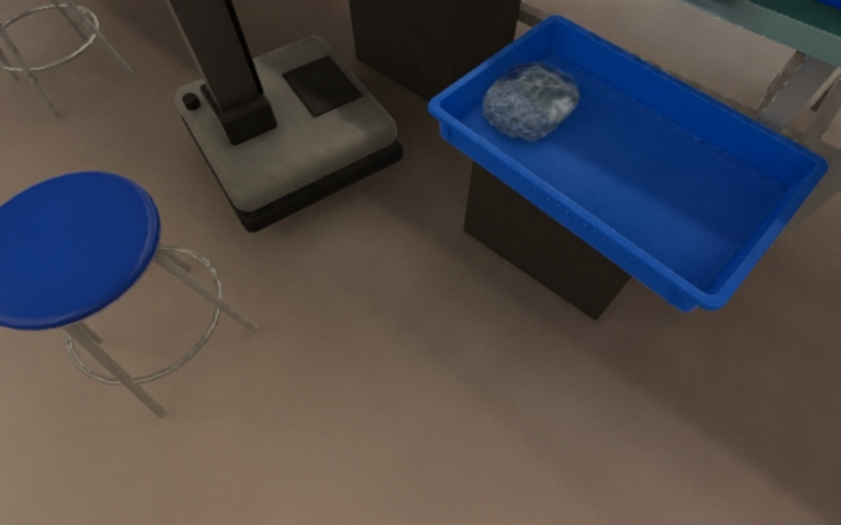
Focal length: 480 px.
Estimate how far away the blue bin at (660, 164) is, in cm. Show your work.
True size ≈ 57.9 cm
Edge pixels: (499, 51), (768, 247)
Size in pixels = √((768 - 499)² + (247 - 51)²) = 333 px
Depth = focal length × true size / size in pixels = 480 × 57.9 / 333 = 83.5 cm
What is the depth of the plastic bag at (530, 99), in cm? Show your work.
True size ≈ 14.6 cm
Edge pixels: (507, 73), (555, 127)
Size in pixels = √((555 - 507)² + (127 - 73)²) = 72 px
Depth = focal length × true size / size in pixels = 480 × 14.6 / 72 = 97.3 cm
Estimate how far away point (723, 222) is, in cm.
82.8
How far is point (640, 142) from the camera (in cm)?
91.9
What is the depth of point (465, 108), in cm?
94.3
